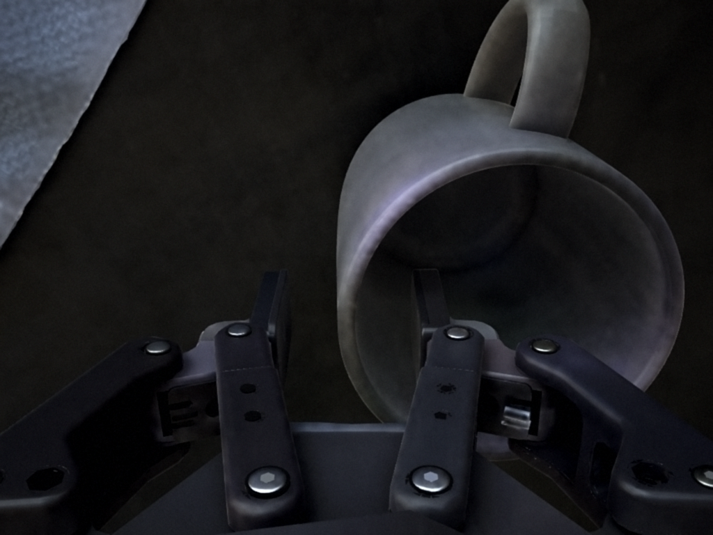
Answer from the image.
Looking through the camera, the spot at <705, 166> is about 28.9 cm away.
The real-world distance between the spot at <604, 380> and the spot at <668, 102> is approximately 16.7 cm.
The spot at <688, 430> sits 13.4 cm from the camera.
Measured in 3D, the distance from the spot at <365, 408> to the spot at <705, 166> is 17.0 cm.
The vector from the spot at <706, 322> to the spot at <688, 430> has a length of 20.5 cm.
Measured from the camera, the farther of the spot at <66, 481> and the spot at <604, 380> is the spot at <604, 380>.
